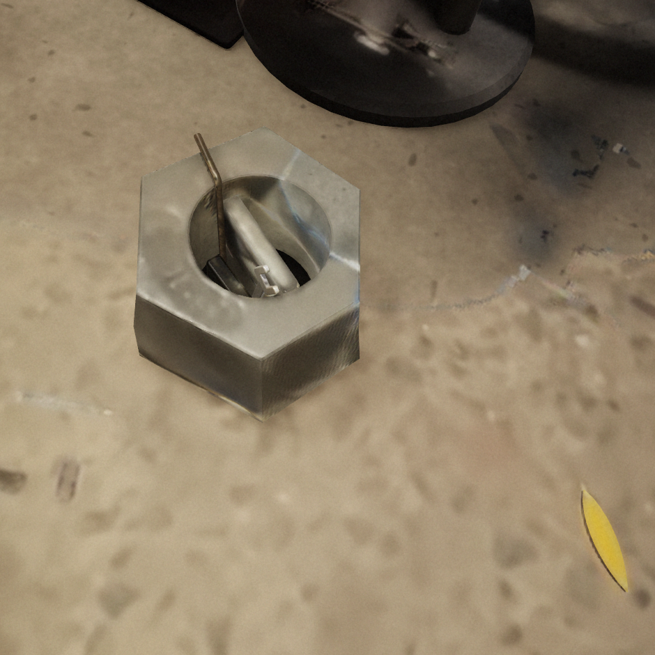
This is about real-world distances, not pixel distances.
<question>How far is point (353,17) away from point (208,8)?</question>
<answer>14 cm</answer>
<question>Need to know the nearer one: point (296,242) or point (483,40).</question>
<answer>Point (296,242)</answer>
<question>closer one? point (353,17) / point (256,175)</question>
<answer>Point (256,175)</answer>
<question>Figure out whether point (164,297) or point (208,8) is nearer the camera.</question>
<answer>Point (164,297)</answer>
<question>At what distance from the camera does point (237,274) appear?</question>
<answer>51 cm</answer>
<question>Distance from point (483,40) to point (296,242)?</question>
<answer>30 cm</answer>
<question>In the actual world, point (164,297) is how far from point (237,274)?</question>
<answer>11 cm</answer>
